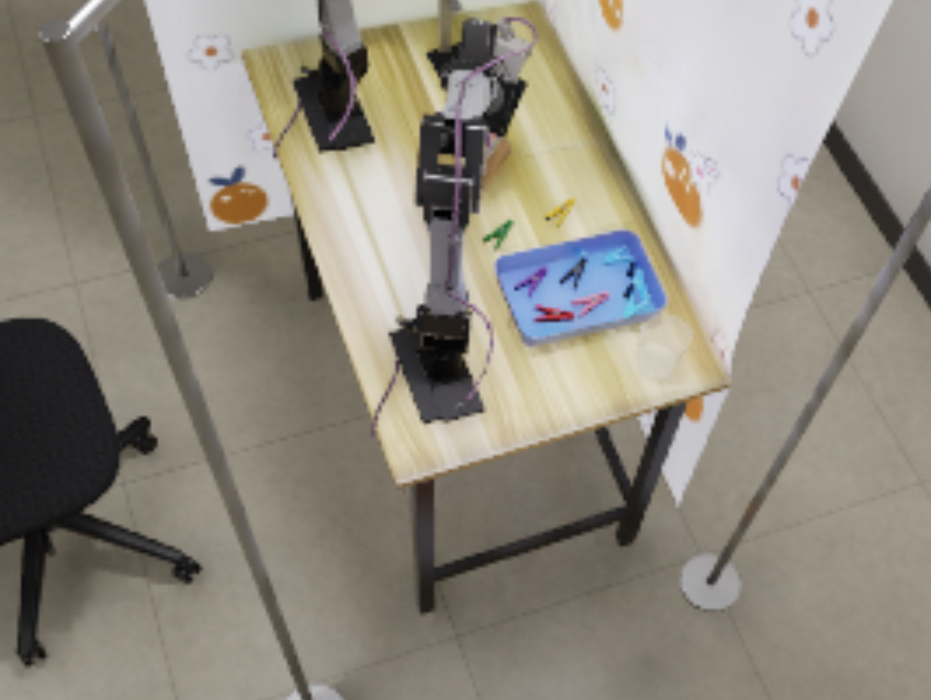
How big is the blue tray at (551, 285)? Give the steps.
Physical span ≈ 27.0 cm
Opposite edges: (508, 303), (653, 269)
Span in the image = √((653 - 508)² + (303 - 269)²) = 149 px
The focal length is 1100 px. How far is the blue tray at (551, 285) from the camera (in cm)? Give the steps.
Distance = focal length · physical span / span in the image = 1100 · 27.0 / 149 = 199.3 cm
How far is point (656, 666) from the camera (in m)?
2.430
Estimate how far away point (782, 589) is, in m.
2.536
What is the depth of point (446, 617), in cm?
244.7
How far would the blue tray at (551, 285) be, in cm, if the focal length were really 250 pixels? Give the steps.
Distance = focal length · physical span / span in the image = 250 · 27.0 / 149 = 45.3 cm
